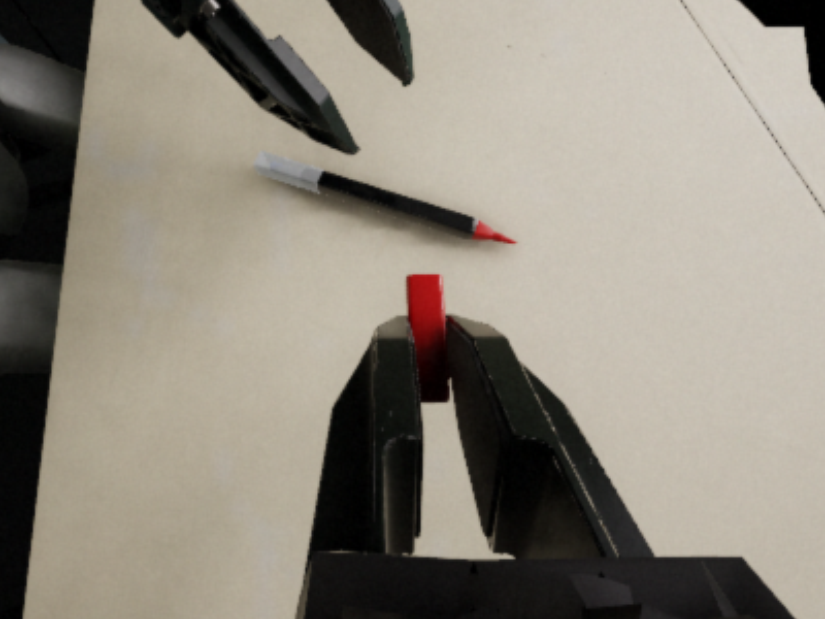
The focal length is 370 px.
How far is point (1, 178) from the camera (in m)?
0.332
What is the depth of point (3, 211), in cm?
33.0
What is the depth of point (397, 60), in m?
0.171
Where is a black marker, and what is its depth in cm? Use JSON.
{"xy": [355, 190], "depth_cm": 19.8}
